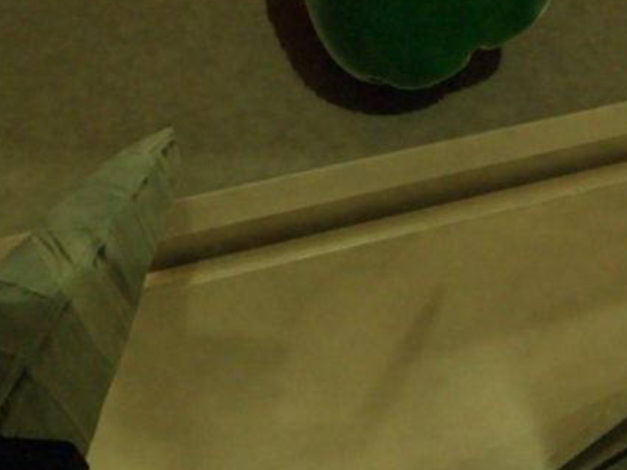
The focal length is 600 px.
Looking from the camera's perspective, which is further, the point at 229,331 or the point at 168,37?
the point at 229,331

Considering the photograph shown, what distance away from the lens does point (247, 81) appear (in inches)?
8.05

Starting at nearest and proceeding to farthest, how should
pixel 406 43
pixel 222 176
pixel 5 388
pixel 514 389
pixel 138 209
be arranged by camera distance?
pixel 5 388, pixel 138 209, pixel 406 43, pixel 222 176, pixel 514 389

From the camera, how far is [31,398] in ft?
0.254

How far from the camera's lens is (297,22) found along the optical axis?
0.720 ft

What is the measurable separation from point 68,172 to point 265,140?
59 mm

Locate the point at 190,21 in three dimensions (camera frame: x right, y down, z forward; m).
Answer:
(-0.043, -0.076, 0.223)

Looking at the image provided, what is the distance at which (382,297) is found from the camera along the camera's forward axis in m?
0.262

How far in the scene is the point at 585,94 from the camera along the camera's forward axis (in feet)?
0.631

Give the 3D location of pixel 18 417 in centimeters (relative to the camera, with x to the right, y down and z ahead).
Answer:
(-3.5, 2.2, 7.5)

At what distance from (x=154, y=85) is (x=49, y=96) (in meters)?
0.034

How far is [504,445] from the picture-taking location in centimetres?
64.3

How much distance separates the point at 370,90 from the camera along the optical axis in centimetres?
19.9

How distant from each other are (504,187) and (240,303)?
0.119 meters

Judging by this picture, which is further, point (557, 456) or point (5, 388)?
point (557, 456)

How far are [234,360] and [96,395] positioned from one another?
18.7 cm

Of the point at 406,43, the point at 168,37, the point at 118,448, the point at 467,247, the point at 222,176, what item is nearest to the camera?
the point at 406,43

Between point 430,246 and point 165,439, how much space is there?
20.4cm

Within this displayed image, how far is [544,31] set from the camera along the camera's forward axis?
21.0 centimetres

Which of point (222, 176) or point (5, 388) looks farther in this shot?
point (222, 176)

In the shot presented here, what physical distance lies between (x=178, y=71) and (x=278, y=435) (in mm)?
263

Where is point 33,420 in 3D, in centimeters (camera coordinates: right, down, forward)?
(-3.5, 2.3, 7.8)

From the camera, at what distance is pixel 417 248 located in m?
0.234
